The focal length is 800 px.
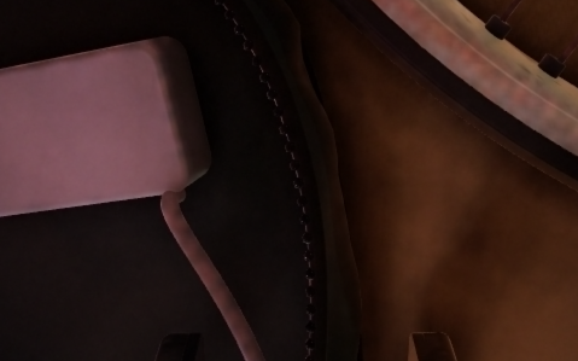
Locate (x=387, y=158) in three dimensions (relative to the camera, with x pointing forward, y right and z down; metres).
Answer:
(0.143, 0.018, -0.004)

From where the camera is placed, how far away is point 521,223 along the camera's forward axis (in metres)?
0.14

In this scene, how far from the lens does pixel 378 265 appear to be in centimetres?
14.9

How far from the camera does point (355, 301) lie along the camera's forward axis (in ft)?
0.44

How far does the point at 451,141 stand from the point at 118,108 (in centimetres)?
5.7

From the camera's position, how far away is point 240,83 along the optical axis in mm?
143

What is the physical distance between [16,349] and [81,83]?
0.07 metres

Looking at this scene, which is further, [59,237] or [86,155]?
[59,237]

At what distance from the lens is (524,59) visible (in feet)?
0.38

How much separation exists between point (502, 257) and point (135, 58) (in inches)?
2.85

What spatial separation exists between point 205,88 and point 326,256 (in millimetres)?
42

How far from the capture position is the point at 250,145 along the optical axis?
0.476ft

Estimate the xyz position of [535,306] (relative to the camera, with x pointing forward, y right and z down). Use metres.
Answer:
(0.142, 0.044, 0.023)

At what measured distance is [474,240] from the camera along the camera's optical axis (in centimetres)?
14.2

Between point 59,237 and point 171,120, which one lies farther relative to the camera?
point 59,237

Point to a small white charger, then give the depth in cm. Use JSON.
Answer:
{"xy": [34, 145], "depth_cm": 14.3}

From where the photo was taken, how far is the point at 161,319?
16.0cm

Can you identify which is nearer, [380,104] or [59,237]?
[380,104]
